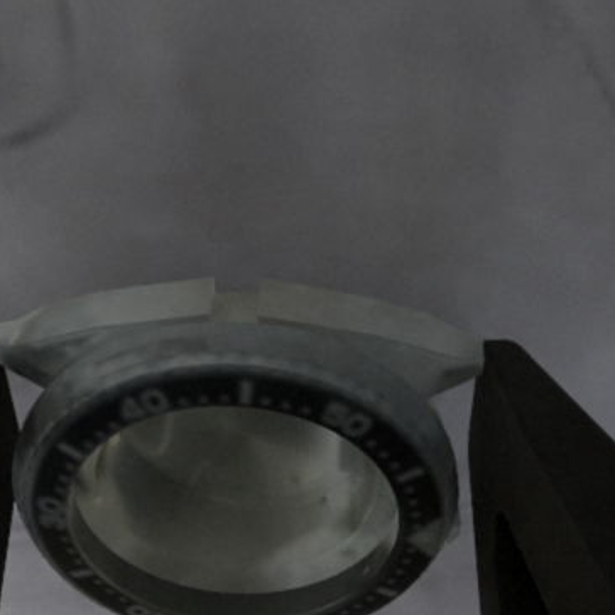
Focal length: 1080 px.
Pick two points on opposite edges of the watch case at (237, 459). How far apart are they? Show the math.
True size: about 3.7 cm
Edges: (21, 428), (459, 491)
Apparent size = sqrt((459 - 21)^2 + (491 - 428)^2) = 443 px
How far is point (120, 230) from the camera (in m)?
0.116
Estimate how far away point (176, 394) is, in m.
0.084
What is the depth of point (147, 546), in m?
0.103
